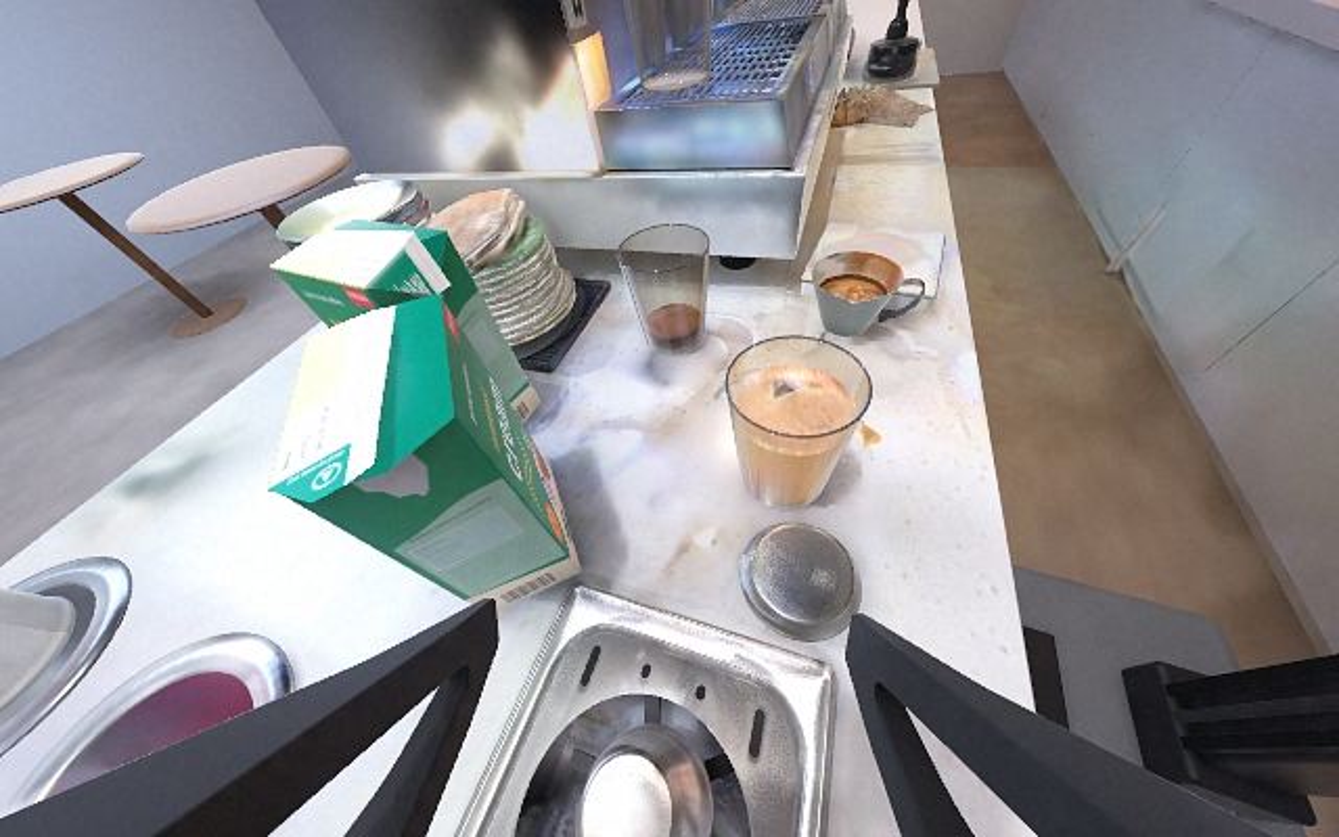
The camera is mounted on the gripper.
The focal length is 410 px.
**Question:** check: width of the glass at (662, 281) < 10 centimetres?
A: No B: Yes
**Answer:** B

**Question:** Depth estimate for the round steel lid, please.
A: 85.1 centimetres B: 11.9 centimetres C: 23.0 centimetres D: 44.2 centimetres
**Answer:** C

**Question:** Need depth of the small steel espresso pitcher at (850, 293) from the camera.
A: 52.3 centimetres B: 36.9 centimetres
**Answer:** B

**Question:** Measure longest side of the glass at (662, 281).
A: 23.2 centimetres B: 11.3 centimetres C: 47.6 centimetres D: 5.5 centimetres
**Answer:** B

